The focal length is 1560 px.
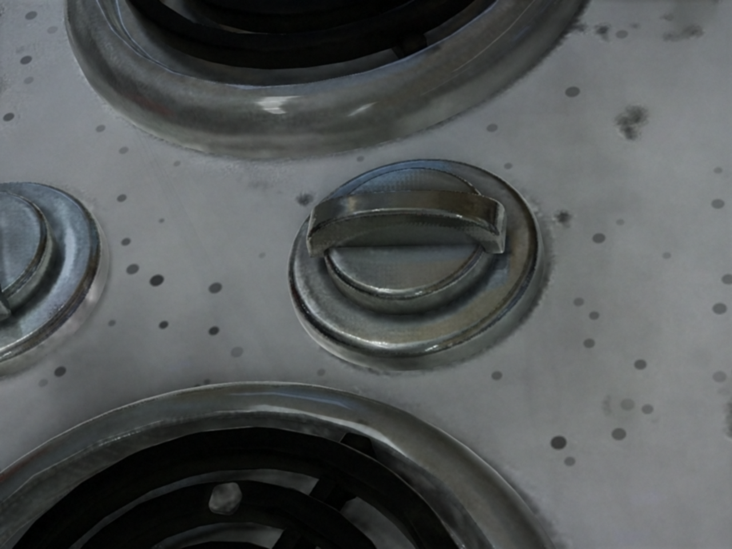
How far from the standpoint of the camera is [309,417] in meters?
0.290

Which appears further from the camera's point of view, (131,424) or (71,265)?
(71,265)

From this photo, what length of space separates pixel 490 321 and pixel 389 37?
0.078 m

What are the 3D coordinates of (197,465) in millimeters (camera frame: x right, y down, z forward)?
(-31, 35, 284)

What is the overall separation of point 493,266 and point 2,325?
104mm

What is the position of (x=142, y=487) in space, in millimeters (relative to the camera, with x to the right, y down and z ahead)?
(-41, 39, 284)

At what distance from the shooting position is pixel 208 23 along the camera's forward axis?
0.377m

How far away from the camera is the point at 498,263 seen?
0.313 m

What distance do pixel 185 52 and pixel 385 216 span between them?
82 millimetres

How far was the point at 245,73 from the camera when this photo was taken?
36.2cm

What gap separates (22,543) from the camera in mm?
277

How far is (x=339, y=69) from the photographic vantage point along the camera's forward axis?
1.171 feet

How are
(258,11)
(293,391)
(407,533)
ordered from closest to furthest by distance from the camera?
(407,533)
(293,391)
(258,11)

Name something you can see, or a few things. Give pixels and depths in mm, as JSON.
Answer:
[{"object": "hob knob", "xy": [372, 248], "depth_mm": 314}]

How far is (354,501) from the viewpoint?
282 millimetres

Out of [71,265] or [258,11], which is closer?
[71,265]

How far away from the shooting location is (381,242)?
0.313m

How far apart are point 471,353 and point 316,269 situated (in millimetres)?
38
